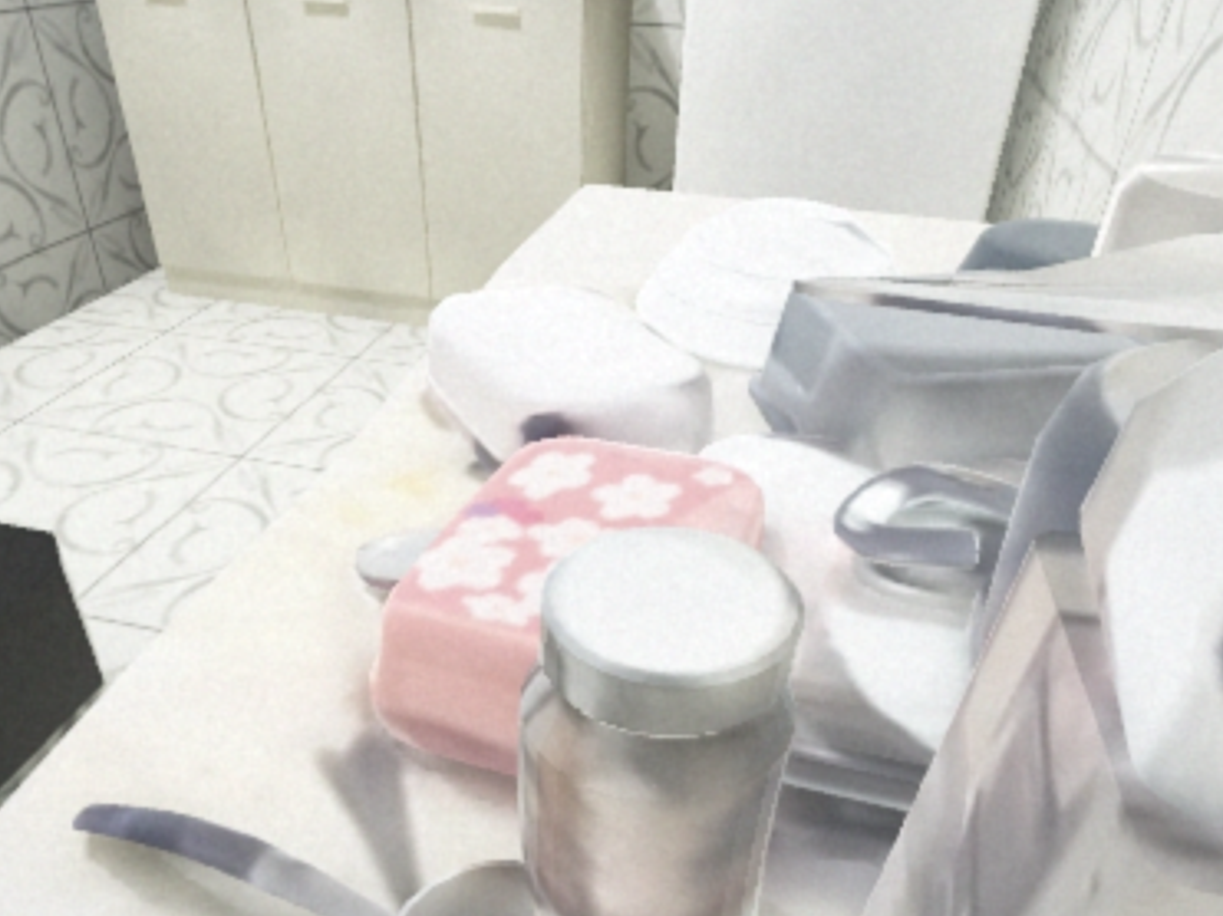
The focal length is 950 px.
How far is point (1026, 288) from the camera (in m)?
0.400
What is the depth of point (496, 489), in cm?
41.2
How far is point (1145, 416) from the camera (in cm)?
18.0
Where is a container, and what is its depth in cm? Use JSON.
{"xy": [585, 855], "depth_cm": 23.7}
